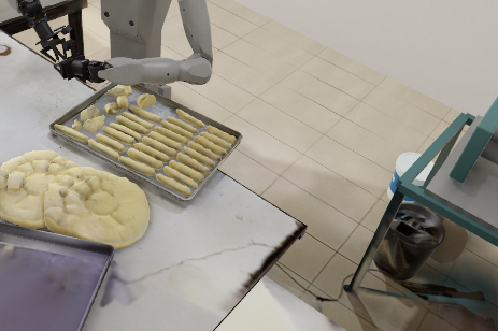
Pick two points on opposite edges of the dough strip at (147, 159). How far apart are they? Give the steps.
Physical span ≈ 15.2 cm
Opposite edges: (128, 150), (162, 167)
Apparent span = √((162 - 128)² + (167 - 150)²) = 38 px
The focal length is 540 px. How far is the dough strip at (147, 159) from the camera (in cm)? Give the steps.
Depth = focal length × physical span / apparent span = 540 × 15.2 / 38 = 216.0 cm
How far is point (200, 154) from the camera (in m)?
2.11
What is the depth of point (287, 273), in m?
3.01
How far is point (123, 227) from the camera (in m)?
1.82
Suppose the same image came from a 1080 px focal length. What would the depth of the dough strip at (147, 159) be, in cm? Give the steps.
Depth = focal length × physical span / apparent span = 1080 × 15.2 / 38 = 432.0 cm
